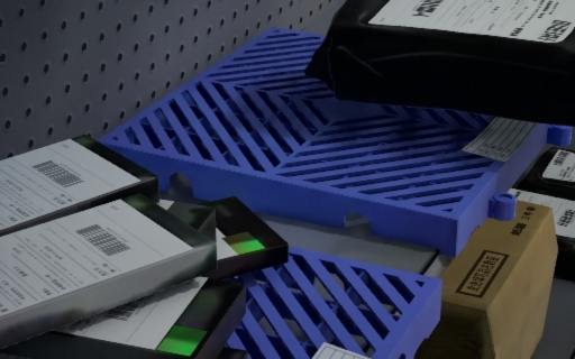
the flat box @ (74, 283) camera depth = 0.67 m.
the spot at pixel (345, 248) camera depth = 0.93 m.
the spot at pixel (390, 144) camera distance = 1.02 m.
